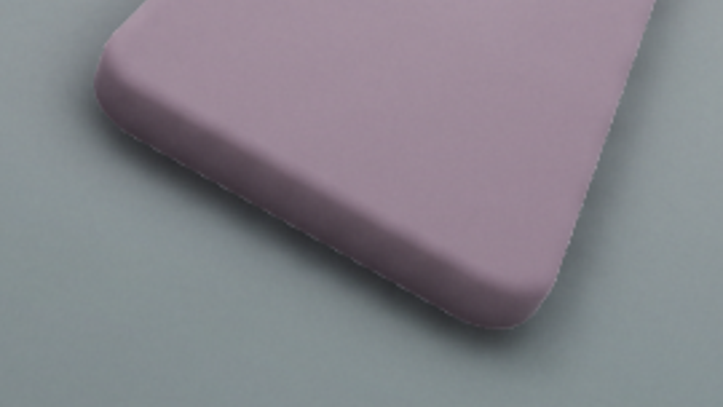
The camera sees pixel (512, 378) at a depth of 17.9cm.
Pixel (306, 389) and pixel (129, 153) sit about 3.8cm from each other.
Of pixel (370, 78) and pixel (38, 303), the more distant from the viewpoint is pixel (370, 78).
Pixel (352, 135) lies at a distance from pixel (370, 78) of about 1.3cm.
Pixel (306, 389) is at a depth of 16.5cm.
Relative to the camera, pixel (694, 365) sits at a depth of 19.4cm.
